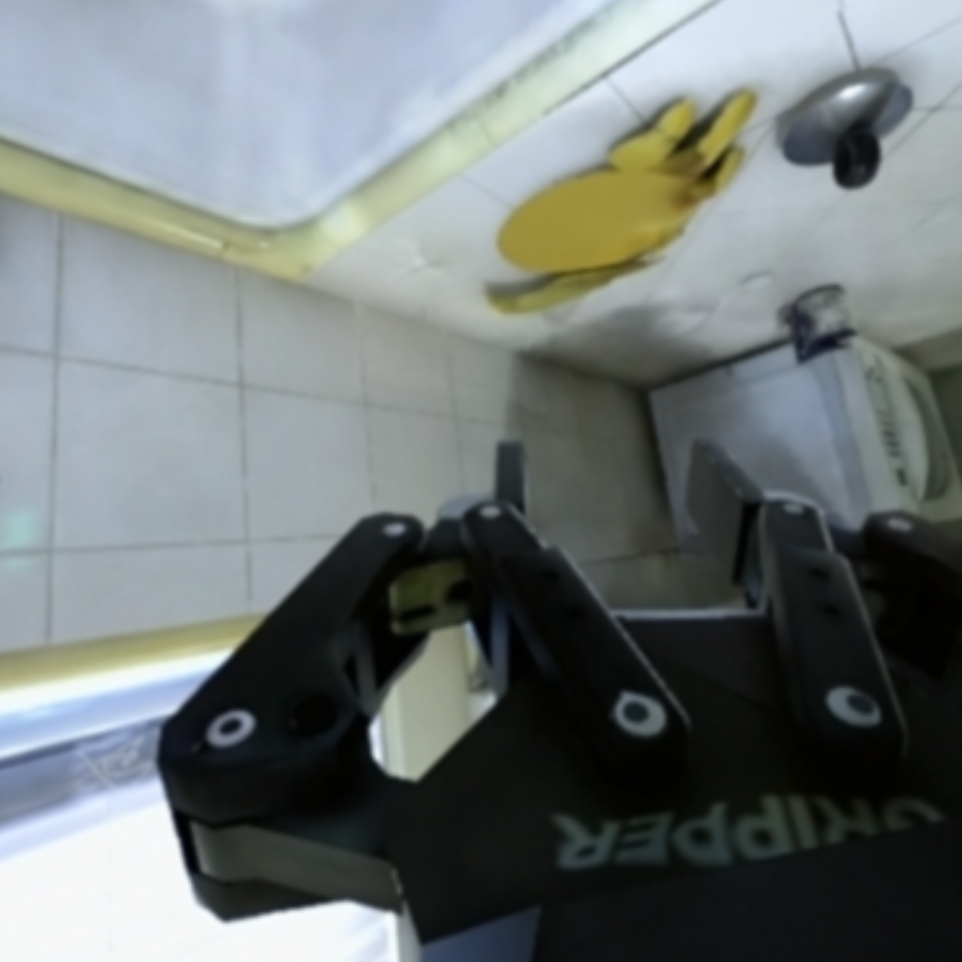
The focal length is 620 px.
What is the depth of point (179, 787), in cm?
7.1
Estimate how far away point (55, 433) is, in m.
0.343
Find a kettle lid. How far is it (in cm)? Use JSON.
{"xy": [852, 109], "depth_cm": 35.9}
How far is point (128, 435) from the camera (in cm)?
37.2
